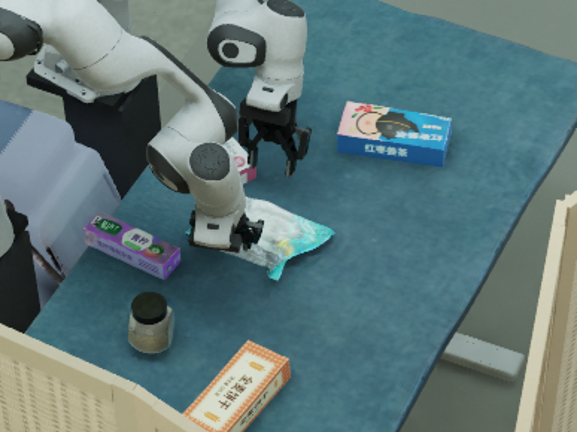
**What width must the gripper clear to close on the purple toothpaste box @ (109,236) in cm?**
7 centimeters.

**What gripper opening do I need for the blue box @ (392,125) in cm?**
10 centimeters.

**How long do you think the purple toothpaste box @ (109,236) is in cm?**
19 centimeters.

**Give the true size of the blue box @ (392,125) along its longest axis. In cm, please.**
21 centimeters.

